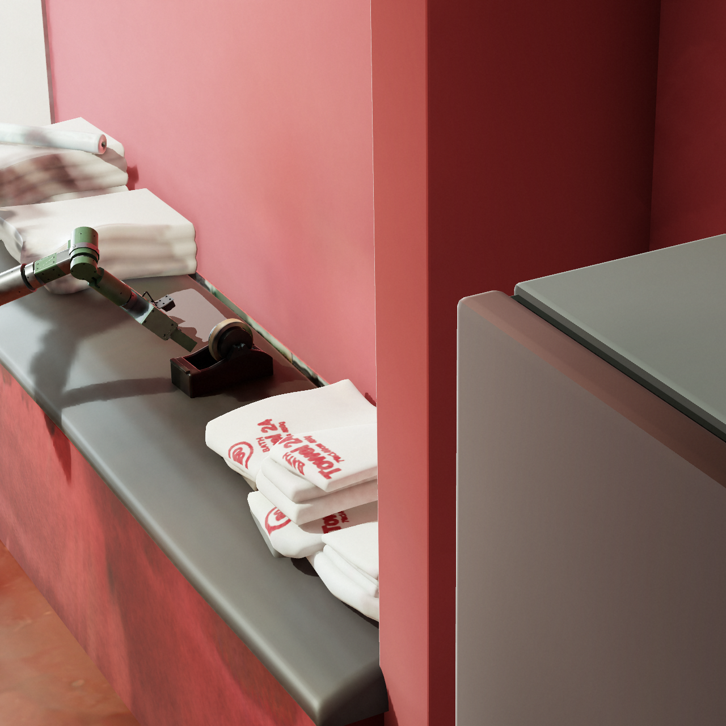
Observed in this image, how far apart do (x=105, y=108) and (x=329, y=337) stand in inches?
46.98

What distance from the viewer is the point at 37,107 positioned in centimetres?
552.8

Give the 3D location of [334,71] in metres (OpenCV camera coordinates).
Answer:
(-0.052, -0.545, 3.997)

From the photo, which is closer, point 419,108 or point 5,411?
point 419,108

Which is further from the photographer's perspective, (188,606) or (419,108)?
(188,606)

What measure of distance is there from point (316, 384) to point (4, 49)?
161.6 centimetres

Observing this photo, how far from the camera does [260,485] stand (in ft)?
12.52

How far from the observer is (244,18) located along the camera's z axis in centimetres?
432.6

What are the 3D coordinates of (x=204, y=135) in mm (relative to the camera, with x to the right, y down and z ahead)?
(-345, -495, 4658)

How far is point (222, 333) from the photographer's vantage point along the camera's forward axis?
429.5 centimetres

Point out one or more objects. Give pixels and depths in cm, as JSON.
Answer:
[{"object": "black spool", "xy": [238, 336], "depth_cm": 430.4}, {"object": "folded white towel", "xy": [351, 460], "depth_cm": 368.7}, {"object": "beige tape roll", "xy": [216, 331], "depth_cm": 429.6}, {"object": "dark tape dispenser", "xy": [201, 380], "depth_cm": 427.4}]

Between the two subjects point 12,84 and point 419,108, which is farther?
point 12,84

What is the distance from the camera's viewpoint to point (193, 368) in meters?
4.28

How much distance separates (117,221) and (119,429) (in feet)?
2.32

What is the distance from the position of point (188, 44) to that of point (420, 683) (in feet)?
5.98

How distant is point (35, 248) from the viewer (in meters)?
4.72

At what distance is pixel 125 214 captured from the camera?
484.2 cm

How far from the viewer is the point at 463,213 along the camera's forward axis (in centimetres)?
298.5
